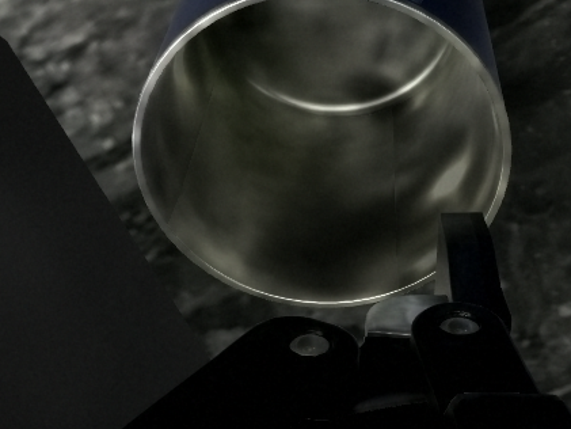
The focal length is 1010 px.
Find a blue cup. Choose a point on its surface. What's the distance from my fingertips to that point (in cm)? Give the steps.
Where the fingertips would meet: pixel (557, 271), depth ≈ 17.0 cm
Blue cup: pixel (354, 79), depth ≈ 32.5 cm
Forward = object depth − fingertip depth = 32.5 − 17.0 = 15.5 cm
Right of the fingertips ≈ -3.5 cm
Down from the fingertips ≈ -3.0 cm
Total distance = √(forward² + right² + down²) = √(15.5² + (-3.5)² + (-3.0)²) = 16.2 cm
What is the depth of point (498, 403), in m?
0.099
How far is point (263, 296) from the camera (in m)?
0.251
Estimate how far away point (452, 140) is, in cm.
28.2
